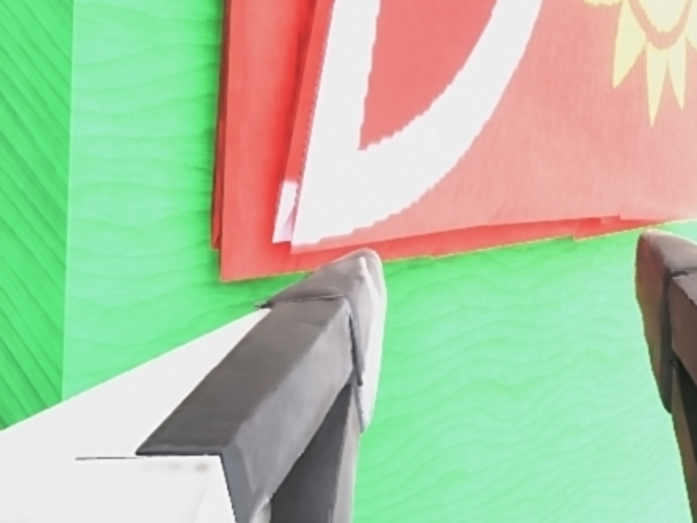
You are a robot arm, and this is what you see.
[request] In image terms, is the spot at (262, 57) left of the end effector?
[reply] Yep.
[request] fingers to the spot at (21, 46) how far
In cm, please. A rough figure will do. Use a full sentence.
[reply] The Euclidean distance from the gripper fingertips to the spot at (21, 46) is 8 centimeters.
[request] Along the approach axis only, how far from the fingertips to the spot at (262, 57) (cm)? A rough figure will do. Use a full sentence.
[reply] For the fingertips to be even with the spot at (262, 57), the arm must advance 3 centimeters.
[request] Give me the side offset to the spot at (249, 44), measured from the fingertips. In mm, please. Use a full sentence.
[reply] Lining my fingers up with the spot at (249, 44) takes a sideways move of 43 millimeters to the left.
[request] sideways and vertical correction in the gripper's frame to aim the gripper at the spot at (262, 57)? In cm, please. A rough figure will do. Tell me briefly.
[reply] Move 4 centimeters to the left and 2 centimeters up.
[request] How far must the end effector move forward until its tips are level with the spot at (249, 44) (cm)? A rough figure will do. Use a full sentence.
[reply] The spot at (249, 44) lies ahead of the gripper tips, along the gripper axis, by 3 centimeters.
